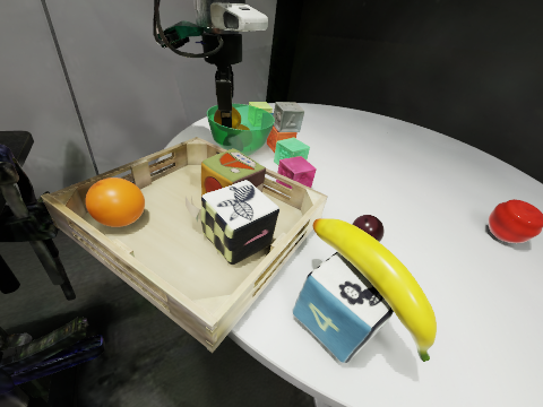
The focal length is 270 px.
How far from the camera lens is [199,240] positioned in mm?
402

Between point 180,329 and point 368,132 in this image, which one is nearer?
point 368,132

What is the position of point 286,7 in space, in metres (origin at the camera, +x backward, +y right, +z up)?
(-1.431, 0.082, 1.045)

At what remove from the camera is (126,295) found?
1100 mm

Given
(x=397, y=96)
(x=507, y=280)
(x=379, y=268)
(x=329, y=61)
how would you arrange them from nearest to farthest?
(x=379, y=268), (x=507, y=280), (x=397, y=96), (x=329, y=61)

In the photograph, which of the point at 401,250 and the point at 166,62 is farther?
the point at 166,62

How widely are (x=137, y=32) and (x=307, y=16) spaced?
2.832 ft

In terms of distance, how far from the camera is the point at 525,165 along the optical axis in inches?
32.68

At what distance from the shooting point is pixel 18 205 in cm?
37.3

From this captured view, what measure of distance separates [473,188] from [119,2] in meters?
1.39

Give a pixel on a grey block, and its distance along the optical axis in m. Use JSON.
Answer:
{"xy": [294, 119], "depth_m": 0.626}

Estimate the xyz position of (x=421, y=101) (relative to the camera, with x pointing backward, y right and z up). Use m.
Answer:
(-1.049, 0.589, 0.402)

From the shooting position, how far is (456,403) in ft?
0.91

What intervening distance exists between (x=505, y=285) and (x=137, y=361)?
1.05 m

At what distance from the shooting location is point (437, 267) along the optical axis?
0.43 m

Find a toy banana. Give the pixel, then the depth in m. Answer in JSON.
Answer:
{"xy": [339, 239], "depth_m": 0.298}

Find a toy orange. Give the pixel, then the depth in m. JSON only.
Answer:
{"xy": [108, 199], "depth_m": 0.359}

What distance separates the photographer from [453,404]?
10.87 inches

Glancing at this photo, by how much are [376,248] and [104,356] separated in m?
1.05

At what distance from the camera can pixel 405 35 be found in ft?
3.42

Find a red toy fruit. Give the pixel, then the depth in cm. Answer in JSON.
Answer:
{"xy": [515, 219], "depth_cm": 46.3}
